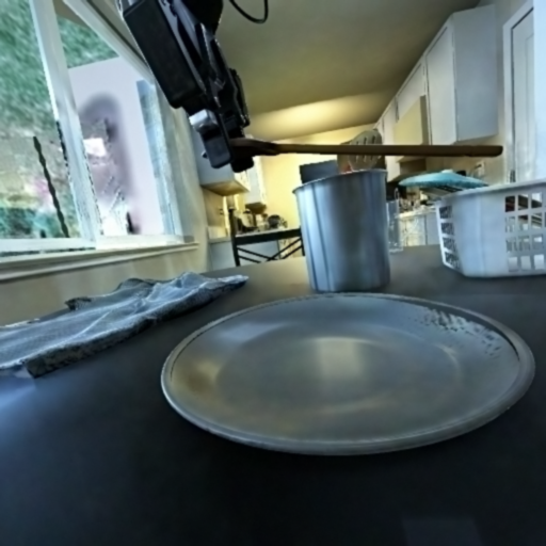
the silver container seen at <340, 236> rearward offset from the spot at <517, 509> ... 29.5cm.
closer to viewer the black chair seen at <240, 241> vs the spot at <245, 494> ... The spot at <245, 494>.
viewer distance to the clear mug seen at <394, 242> ... 78.4cm.
the gray plate seen at <378, 380> distance to camera ... 15.7cm.
camera-nearest of the white basket seen at <483, 235> and the wooden spoon seen at <240, 148> ... The wooden spoon.
estimated depth of the spot at <542, 416> ... 11.8cm.
farther item, the spot at <387, 321> vs the blue gray cloth seen at <89, 320> ... The blue gray cloth seen at <89, 320>.
